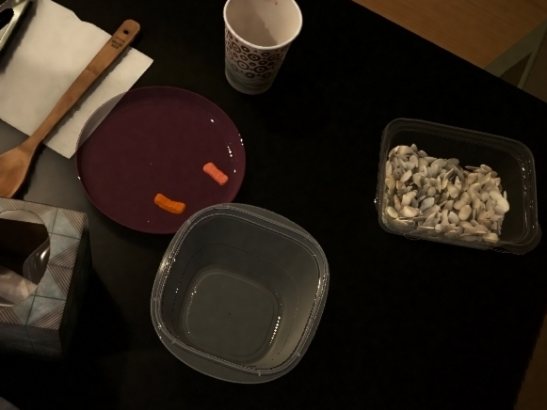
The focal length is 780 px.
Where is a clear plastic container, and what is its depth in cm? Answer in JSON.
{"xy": [444, 137], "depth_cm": 90.2}
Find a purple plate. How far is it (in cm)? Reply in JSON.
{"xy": [138, 148], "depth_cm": 87.7}
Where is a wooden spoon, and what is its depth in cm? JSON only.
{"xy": [23, 154], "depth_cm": 83.8}
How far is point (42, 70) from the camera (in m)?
0.90
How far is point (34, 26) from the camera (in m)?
0.92
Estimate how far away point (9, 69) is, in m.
0.89
